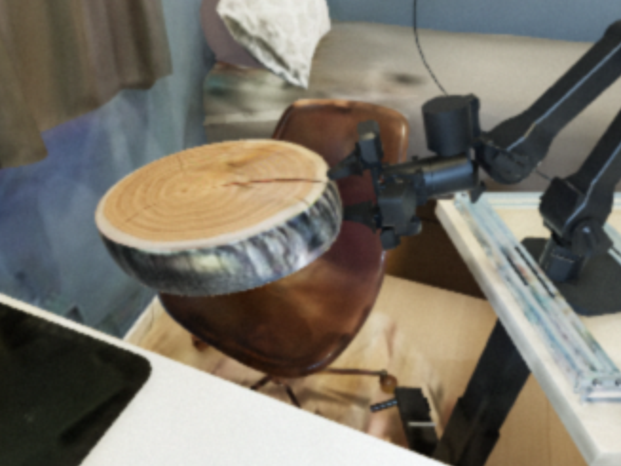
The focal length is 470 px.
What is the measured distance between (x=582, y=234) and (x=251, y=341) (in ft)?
2.106

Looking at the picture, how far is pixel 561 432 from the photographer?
4.811ft

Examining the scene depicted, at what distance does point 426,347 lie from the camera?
1.712 m

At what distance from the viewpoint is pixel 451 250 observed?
1.897 metres

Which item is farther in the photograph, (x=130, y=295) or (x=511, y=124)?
(x=130, y=295)

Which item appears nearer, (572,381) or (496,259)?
(572,381)

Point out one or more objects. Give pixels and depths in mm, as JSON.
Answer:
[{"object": "round log print cushion", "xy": [272, 219], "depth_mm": 584}]

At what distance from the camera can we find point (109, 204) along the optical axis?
66.5cm

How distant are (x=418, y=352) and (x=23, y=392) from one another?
1373 mm

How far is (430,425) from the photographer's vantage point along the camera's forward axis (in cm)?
131.6

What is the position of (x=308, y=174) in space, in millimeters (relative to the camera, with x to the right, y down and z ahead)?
(-9, -84, 680)

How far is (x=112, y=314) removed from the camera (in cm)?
142.6

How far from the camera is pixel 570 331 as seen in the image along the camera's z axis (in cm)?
66.9

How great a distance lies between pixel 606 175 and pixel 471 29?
6.166ft

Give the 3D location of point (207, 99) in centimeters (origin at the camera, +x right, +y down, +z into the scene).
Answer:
(-41.7, -52.3, 181.0)

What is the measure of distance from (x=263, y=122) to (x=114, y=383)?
1368mm

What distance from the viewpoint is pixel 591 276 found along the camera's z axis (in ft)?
2.566

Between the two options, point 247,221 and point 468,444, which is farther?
point 468,444
